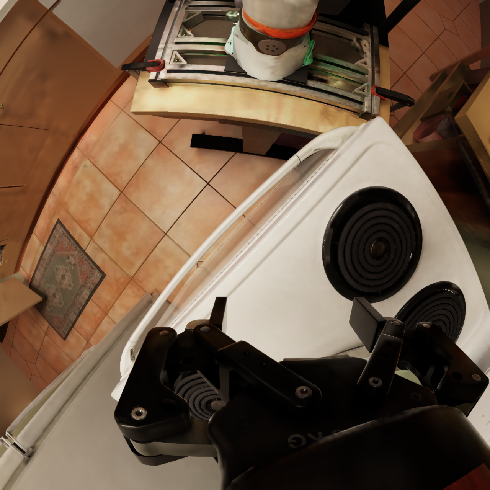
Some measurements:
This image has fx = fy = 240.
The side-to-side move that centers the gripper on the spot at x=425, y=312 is 30.9 centimeters right.
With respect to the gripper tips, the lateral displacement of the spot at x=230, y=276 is 5.5 centimeters left.
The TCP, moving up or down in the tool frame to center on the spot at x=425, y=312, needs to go 12.8 centimeters down.
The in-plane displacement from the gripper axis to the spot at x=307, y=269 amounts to 5.9 centimeters right and 3.8 centimeters down.
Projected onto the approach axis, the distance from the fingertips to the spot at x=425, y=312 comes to 17.1 centimeters.
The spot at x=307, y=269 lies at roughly 35.2 centimeters from the camera.
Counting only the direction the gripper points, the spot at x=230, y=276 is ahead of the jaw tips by 17.8 centimeters.
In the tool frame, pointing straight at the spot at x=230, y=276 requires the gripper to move down.
